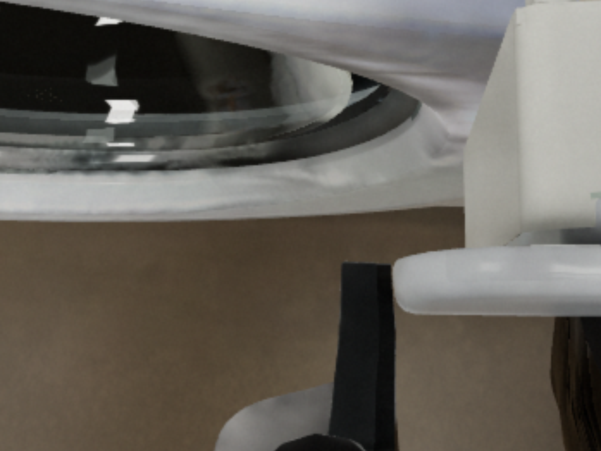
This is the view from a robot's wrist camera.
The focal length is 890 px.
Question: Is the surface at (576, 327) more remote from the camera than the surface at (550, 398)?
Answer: no

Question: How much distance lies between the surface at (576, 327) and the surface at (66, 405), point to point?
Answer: 891 millimeters

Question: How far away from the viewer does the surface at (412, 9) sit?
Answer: 179 millimeters

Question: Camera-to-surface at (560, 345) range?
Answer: 123 millimeters

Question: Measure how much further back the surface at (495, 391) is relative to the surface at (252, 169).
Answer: 381 millimeters

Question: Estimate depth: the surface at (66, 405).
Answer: 948 millimeters

